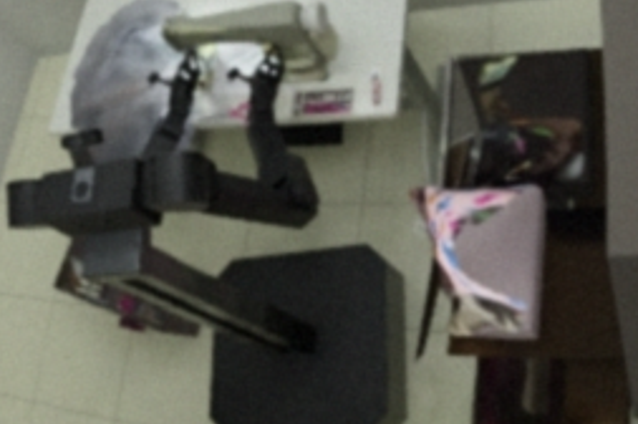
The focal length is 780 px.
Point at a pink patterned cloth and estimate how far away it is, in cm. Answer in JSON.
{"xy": [493, 233], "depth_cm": 172.5}
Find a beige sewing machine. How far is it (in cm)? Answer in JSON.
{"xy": [248, 29], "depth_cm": 207.9}
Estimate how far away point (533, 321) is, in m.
1.652
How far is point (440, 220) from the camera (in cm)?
179.8
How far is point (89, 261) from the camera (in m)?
1.642
